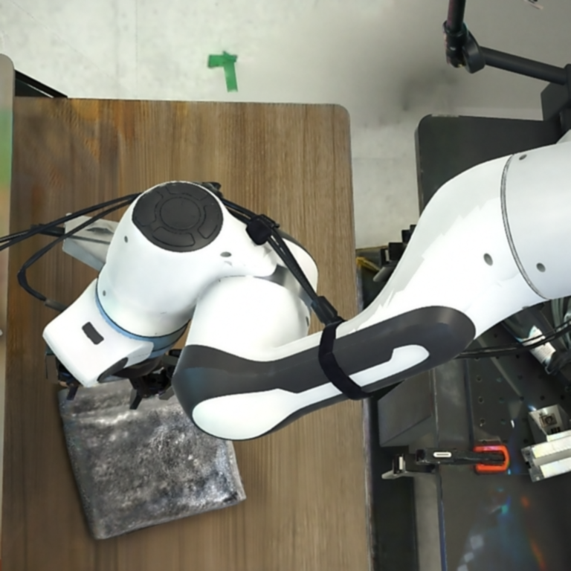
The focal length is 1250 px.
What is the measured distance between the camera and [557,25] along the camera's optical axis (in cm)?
240.9

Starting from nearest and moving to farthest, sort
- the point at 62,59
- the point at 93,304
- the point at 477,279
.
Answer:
the point at 477,279 → the point at 93,304 → the point at 62,59

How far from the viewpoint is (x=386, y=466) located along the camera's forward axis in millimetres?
2121

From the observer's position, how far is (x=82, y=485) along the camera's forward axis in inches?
54.02

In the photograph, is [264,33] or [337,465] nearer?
[337,465]

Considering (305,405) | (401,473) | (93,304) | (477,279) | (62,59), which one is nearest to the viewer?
(477,279)

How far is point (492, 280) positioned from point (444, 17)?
158.1 centimetres

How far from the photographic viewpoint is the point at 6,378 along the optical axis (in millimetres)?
1287

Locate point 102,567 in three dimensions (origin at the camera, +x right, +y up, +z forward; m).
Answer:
(-0.201, -0.310, 1.376)

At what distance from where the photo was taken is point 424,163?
1532 millimetres

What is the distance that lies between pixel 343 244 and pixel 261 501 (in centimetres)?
32.0

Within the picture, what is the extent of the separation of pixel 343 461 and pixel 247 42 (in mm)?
1095

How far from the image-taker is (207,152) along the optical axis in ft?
4.93

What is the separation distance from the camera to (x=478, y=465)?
1431 mm

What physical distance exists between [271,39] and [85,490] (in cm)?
118.3

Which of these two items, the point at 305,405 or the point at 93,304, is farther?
the point at 93,304

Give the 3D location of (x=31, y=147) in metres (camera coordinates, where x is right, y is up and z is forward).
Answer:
(-0.299, 0.162, 1.475)

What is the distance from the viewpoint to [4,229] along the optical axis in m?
1.32

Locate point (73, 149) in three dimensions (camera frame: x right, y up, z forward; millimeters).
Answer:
(-251, 160, 1481)

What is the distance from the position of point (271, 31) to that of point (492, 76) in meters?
0.43

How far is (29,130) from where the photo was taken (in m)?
1.48

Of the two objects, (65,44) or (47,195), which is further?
(65,44)

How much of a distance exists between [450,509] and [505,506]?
6.5 cm
